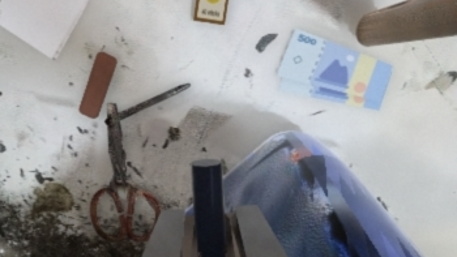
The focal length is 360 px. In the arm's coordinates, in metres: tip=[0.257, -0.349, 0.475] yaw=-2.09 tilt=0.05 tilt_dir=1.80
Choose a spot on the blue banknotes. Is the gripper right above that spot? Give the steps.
Blue banknotes: pixel (315, 51)
Where the gripper would land: (213, 74)
Offset right in the picture ≈ 0.123 m
Offset up in the picture ≈ 0.022 m
Picture right, in the arm's axes = (cos(yaw), sin(yaw)) = (cos(-2.09), sin(-2.09)) = (-0.496, -0.868)
Picture up, in the arm's axes = (-sin(yaw), cos(yaw)) = (0.868, -0.496)
Move = offset right · picture right + offset up · picture up = 0.123 · (-0.496, -0.868) + 0.022 · (0.868, -0.496) = (-0.042, -0.118) m
Goal = tip + move = (0.257, -0.349) + (-0.042, -0.118) = (0.215, -0.467) m
Distance to move = √((-0.042)² + (-0.118)²) = 0.125 m
Lined up (within 0.02 m)? 0.125 ≥ 0.02, so no
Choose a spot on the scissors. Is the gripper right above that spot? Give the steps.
Scissors: pixel (119, 178)
Where the gripper would land: (213, 74)
Offset right in the picture ≈ -0.132 m
Offset up in the picture ≈ -0.128 m
Picture right, in the arm's axes = (cos(yaw), sin(yaw)) = (cos(-2.09), sin(-2.09)) = (-0.496, -0.868)
Picture up, in the arm's axes = (-sin(yaw), cos(yaw)) = (0.868, -0.496)
Move = offset right · picture right + offset up · picture up = -0.132 · (-0.496, -0.868) + (-0.128) · (0.868, -0.496) = (-0.046, 0.178) m
Goal = tip + move = (0.257, -0.349) + (-0.046, 0.178) = (0.211, -0.171) m
Distance to move = √((-0.046)² + 0.178²) = 0.184 m
Lined up (within 0.02 m)? 0.184 ≥ 0.02, so no
